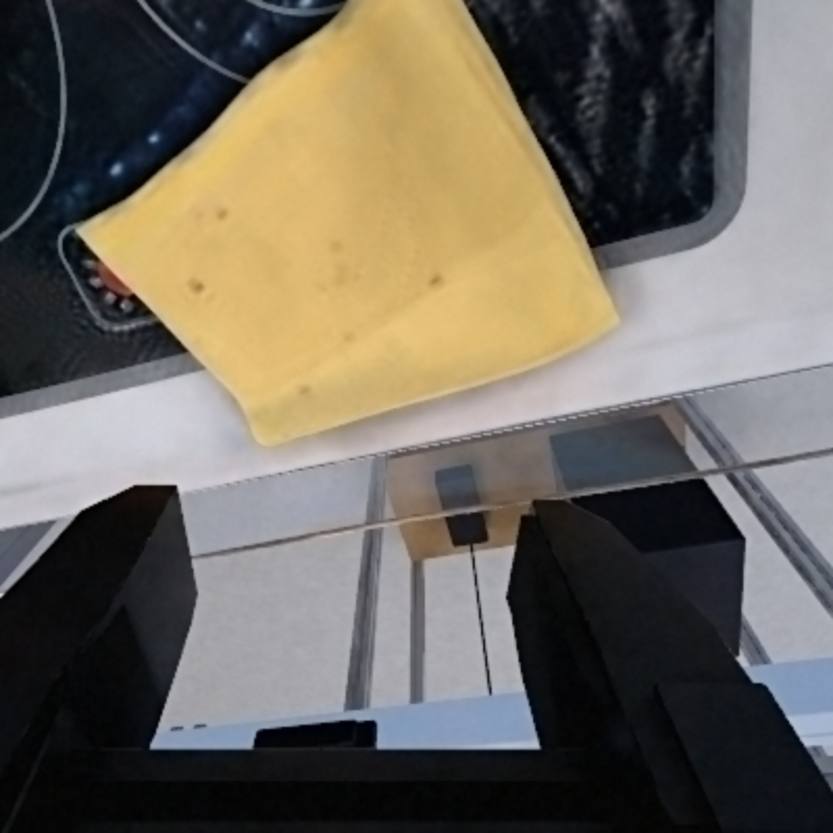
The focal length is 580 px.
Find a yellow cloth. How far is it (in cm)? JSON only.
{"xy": [432, 173], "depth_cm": 13.3}
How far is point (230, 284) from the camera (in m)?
0.152
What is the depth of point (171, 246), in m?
0.148
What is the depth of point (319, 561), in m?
1.165
